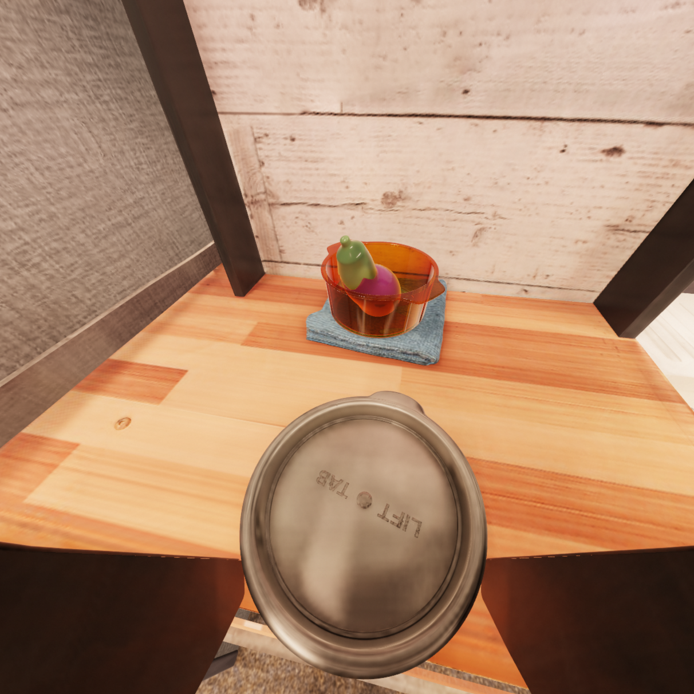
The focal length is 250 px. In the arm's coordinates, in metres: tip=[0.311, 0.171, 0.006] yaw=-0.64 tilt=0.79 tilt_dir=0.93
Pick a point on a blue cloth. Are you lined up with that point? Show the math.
Blue cloth: pixel (418, 343)
Going straight down, the gripper lands at: (362, 579)
Offset right in the image ≈ 0.040 m
Offset up in the image ≈ 0.127 m
Image right, in the arm's axes = (cos(yaw), sin(yaw)) = (cos(-0.64), sin(-0.64)) = (0.802, -0.597)
Image up, in the arm's axes = (-sin(yaw), cos(yaw)) = (0.597, 0.802)
Move = offset right · image right + offset up · image up = 0.040 · (0.802, -0.597) + 0.127 · (0.597, 0.802) = (0.108, 0.078) m
New position = tip + move = (0.311, 0.171) + (0.108, 0.078) = (0.419, 0.249) m
Distance to move = √(0.108² + 0.078²) = 0.133 m
Lined up (within 0.02 m)? 0.133 ≥ 0.02, so no
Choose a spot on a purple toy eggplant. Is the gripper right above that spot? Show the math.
Purple toy eggplant: pixel (374, 280)
Going straight down, the gripper lands at: (362, 579)
Offset right in the image ≈ 0.008 m
Offset up in the image ≈ 0.143 m
Image right, in the arm's axes = (cos(yaw), sin(yaw)) = (cos(-0.64), sin(-0.64)) = (0.802, -0.597)
Image up, in the arm's axes = (-sin(yaw), cos(yaw)) = (0.597, 0.802)
Move = offset right · image right + offset up · image up = 0.008 · (0.802, -0.597) + 0.143 · (0.597, 0.802) = (0.092, 0.110) m
New position = tip + move = (0.311, 0.171) + (0.092, 0.110) = (0.403, 0.281) m
Distance to move = √(0.092² + 0.110²) = 0.143 m
Lined up (within 0.02 m)? 0.143 ≥ 0.02, so no
